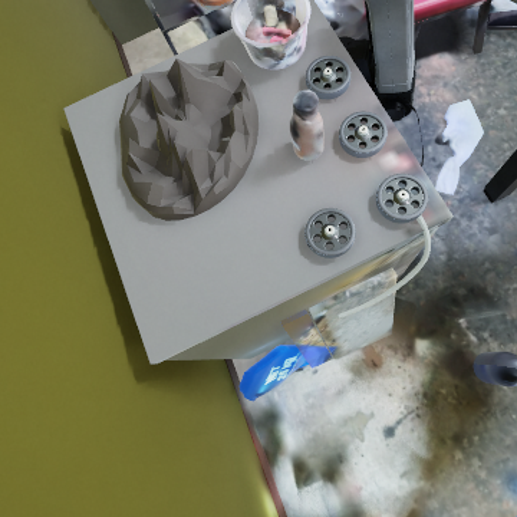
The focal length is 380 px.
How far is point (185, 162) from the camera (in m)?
0.408
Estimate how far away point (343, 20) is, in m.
0.992
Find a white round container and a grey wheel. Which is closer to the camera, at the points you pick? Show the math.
White round container: at (267, 55), depth ≈ 45.4 cm
Grey wheel: at (401, 198), depth ≈ 40.7 cm
Compare the depths: 40.7 < 45.4
Closer to the camera: grey wheel
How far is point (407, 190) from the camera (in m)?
0.412
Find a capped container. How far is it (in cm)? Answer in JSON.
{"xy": [308, 128], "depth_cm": 39.0}
